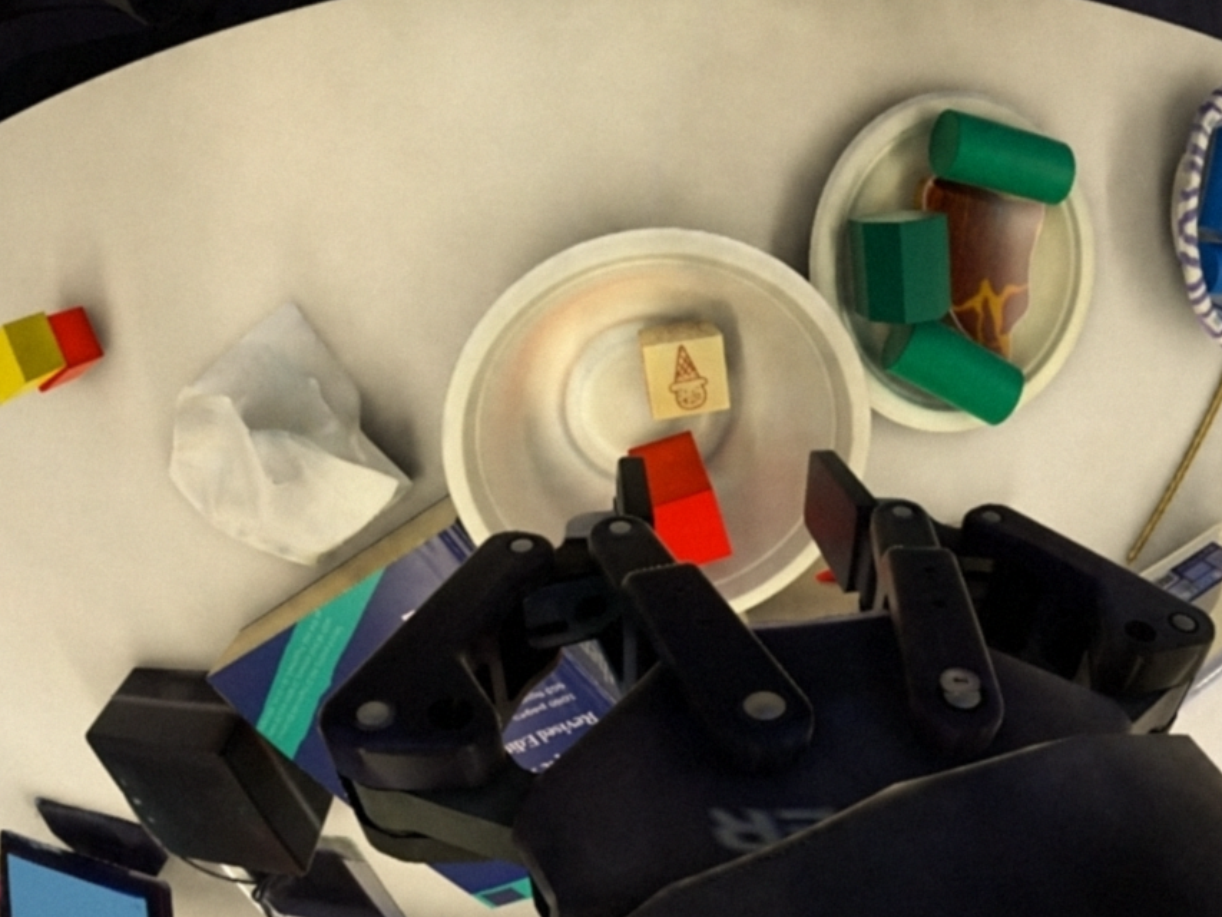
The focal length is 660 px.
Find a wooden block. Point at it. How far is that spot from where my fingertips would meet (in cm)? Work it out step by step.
Where the fingertips would meet: at (725, 482), depth: about 17.1 cm
Wooden block: at (696, 356), depth: about 24.2 cm
Forward = object depth - fingertip depth = 24.2 - 17.1 = 7.1 cm
Right of the fingertips: about 0.0 cm
Down from the fingertips: about -3.6 cm
Distance = sqrt(forward^2 + right^2 + down^2) = sqrt(7.1^2 + 0.0^2 + (-3.6)^2) = 8.0 cm
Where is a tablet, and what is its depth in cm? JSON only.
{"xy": [111, 910], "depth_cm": 30.4}
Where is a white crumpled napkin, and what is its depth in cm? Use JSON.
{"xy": [298, 476], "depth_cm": 22.9}
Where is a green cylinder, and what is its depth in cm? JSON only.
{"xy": [908, 347], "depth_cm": 25.0}
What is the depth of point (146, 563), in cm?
30.2
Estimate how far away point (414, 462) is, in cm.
28.9
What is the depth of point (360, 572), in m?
0.273
